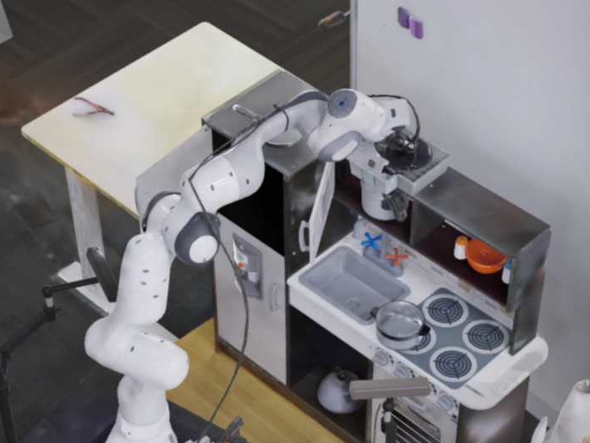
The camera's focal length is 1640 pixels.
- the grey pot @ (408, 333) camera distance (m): 4.14
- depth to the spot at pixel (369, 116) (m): 3.66
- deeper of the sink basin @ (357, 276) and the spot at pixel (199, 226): sink basin @ (357, 276)
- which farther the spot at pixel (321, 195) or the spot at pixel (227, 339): spot at pixel (227, 339)
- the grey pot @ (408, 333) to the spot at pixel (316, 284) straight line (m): 0.32
